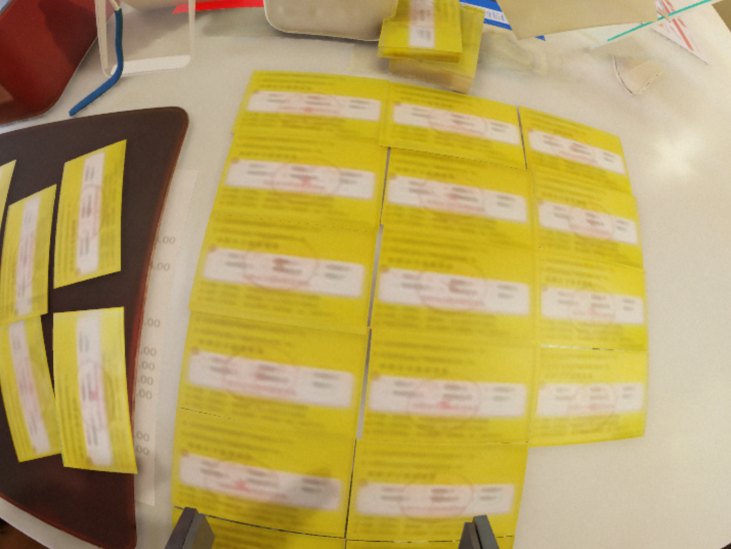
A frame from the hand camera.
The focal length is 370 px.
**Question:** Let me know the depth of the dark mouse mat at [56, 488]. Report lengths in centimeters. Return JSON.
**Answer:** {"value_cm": 13.9}

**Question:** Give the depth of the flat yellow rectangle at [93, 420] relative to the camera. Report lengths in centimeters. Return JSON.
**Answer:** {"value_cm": 15.2}

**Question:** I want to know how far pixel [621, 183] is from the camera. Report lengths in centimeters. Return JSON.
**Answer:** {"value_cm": 21.4}

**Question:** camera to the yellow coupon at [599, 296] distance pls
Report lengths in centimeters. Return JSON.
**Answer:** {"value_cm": 19.2}

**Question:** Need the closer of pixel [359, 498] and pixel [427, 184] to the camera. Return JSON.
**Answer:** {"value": "pixel [359, 498]"}

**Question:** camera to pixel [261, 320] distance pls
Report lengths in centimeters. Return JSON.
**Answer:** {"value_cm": 17.5}

